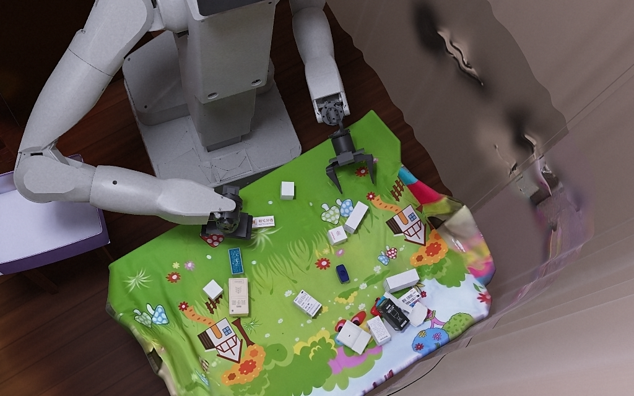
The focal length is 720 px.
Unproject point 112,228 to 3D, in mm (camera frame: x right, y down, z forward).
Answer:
(-733, 110, 2568)

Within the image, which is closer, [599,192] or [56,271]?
[599,192]

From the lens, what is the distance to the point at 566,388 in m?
0.673

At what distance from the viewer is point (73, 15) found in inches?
109.00

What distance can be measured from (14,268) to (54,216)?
187 millimetres

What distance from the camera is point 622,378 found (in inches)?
23.00

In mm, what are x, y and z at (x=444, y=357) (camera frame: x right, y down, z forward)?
(292, 368, 1647)

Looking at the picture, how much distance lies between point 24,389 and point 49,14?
1396 millimetres

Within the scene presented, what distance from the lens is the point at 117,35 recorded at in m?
1.564

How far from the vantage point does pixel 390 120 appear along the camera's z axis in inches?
111.30

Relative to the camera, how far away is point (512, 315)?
161.5cm

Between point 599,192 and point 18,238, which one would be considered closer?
point 599,192

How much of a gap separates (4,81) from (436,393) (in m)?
2.154

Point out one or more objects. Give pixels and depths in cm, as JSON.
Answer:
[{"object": "black box", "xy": [386, 304], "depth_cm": 192.6}, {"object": "beige box", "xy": [241, 283], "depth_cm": 191.0}, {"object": "blue box", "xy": [238, 264], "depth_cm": 194.6}, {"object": "white medicine box", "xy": [384, 335], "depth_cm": 191.6}, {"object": "stool", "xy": [31, 274], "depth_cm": 216.0}, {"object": "large white box", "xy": [407, 278], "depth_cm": 195.0}]

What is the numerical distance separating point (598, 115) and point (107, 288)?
168.7 cm

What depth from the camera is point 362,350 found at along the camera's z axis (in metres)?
1.926

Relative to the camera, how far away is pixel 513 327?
142.3 centimetres
